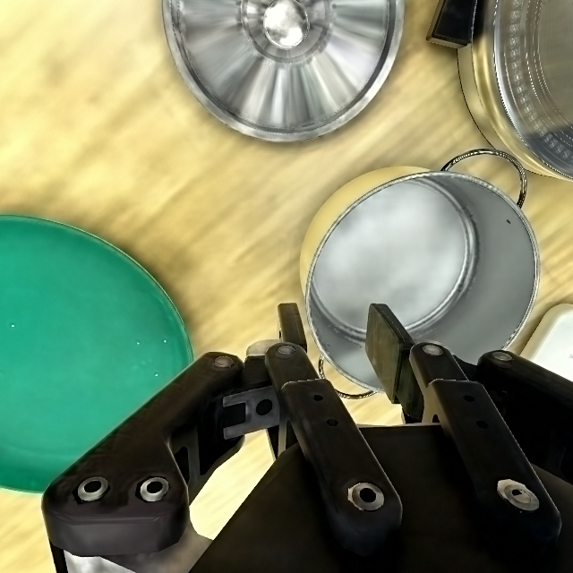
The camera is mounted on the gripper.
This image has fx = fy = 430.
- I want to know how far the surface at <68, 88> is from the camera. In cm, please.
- 22.3 cm.
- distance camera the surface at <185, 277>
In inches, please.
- 10.3 in.
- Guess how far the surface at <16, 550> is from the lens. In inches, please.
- 12.9 in.
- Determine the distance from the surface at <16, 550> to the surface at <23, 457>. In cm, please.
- 9.7 cm.
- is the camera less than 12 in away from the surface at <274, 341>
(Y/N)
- Y.
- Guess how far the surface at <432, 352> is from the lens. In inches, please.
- 4.9 in.
